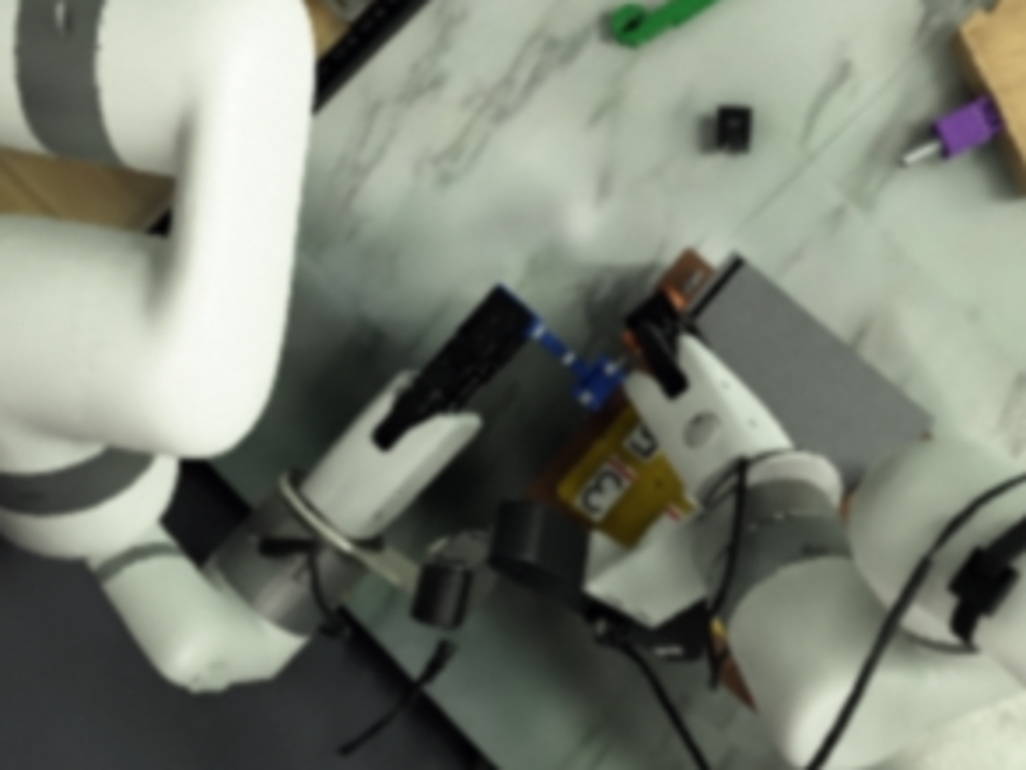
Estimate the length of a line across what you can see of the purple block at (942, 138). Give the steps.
True size ≈ 6.9 cm
Endpoints: (900, 160), (993, 114)
Apparent size = sqrt((993 - 900)^2 + (160 - 114)^2) = 104 px
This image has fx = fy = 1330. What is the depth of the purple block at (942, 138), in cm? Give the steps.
Distance from the camera = focal length * true size / apparent size = 1330 * 6.9 / 104 = 88.2 cm
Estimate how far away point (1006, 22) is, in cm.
94.0
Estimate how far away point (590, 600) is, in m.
0.70
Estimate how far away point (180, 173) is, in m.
0.50
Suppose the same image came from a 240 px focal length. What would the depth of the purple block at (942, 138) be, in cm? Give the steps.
Distance from the camera = focal length * true size / apparent size = 240 * 6.9 / 104 = 15.9 cm
